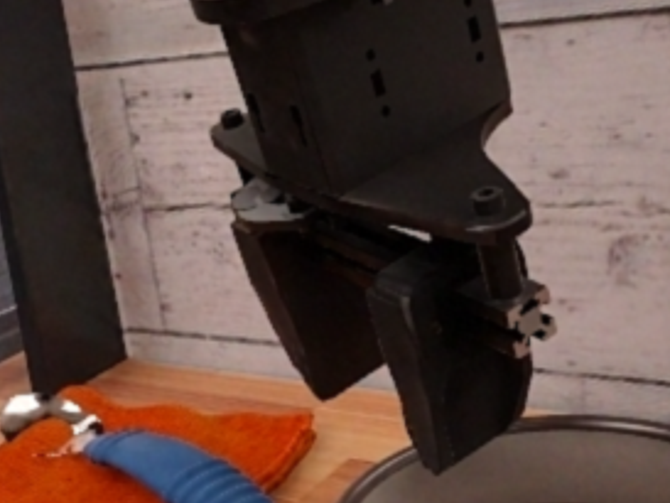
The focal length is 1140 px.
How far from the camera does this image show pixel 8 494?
338 millimetres

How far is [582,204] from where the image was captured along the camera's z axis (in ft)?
1.14

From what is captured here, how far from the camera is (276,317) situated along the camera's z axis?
0.28m

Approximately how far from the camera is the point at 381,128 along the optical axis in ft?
0.74

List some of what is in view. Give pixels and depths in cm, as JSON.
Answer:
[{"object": "spoon", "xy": [190, 474], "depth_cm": 31.4}]

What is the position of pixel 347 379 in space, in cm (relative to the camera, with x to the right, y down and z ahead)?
(0.3, 3.2, 28.0)

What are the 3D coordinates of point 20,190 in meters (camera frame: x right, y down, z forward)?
(-0.116, -0.023, 0.411)

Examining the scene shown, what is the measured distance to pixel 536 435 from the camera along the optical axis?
0.30 meters

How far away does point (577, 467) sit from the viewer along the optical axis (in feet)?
0.97

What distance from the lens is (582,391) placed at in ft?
1.20

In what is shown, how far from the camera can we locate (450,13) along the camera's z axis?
228 mm
